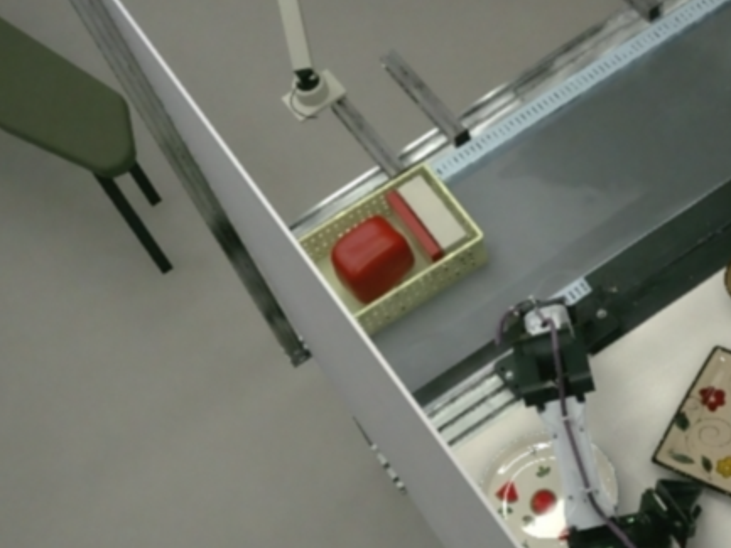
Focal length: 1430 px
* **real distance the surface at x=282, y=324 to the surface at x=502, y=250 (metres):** 0.38
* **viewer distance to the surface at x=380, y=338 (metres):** 2.30
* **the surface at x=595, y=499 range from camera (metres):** 1.78
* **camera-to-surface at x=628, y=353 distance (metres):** 2.16
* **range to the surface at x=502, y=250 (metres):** 2.33
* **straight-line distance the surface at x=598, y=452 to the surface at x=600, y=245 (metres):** 0.38
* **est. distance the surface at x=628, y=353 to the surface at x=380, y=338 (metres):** 0.40
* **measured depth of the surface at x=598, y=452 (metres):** 2.06
